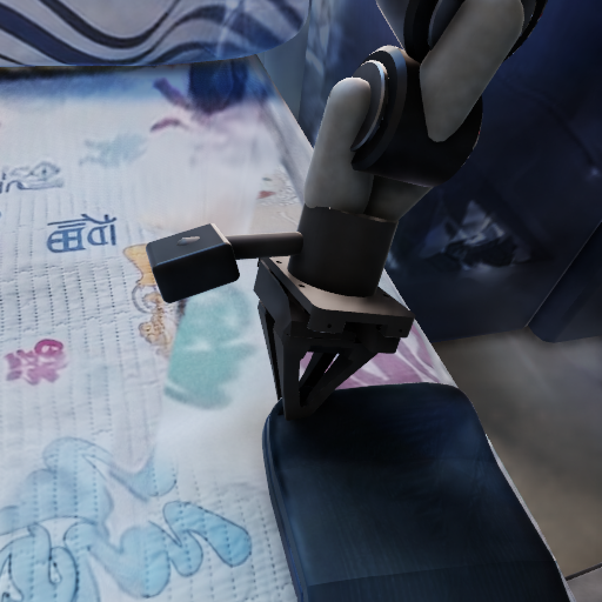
depth of the point at [516, 251]
Round it.
Roughly 0.82 metres from the viewpoint.

Which sits further from the lens, the point at [328, 497] or the point at [415, 248]?
That's the point at [415, 248].

What's nearer the camera in this picture, the point at [176, 45] or the point at [243, 329]?
Looks like the point at [243, 329].

What's the range from the camera to the point at [246, 394]? Round it.
Approximately 0.38 metres.

Tell me the distance from the viewpoint to the point at [26, 228]. Round it.
Its depth is about 0.47 metres.

